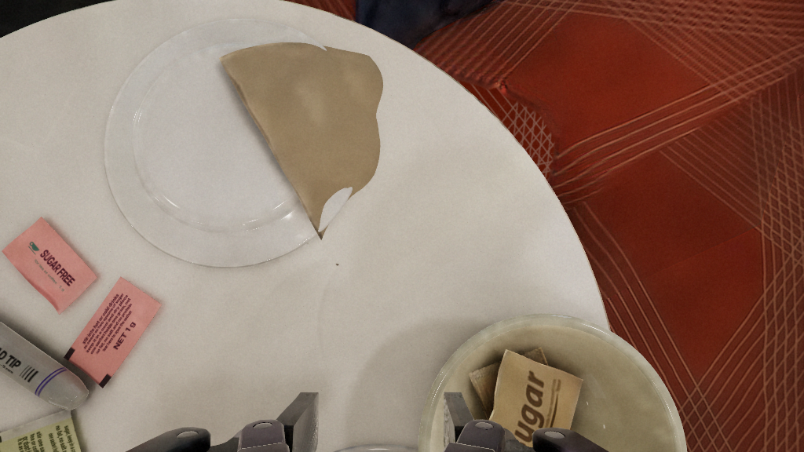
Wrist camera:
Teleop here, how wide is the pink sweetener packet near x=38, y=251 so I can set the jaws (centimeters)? 3.5cm
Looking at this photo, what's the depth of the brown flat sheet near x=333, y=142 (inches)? 10.1in
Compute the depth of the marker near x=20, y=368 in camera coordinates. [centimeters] 22.9cm
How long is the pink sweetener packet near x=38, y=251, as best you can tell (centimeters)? 6.1cm
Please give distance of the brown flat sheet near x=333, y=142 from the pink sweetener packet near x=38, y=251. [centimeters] 21.5cm
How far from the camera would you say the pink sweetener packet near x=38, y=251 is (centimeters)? 25.2cm
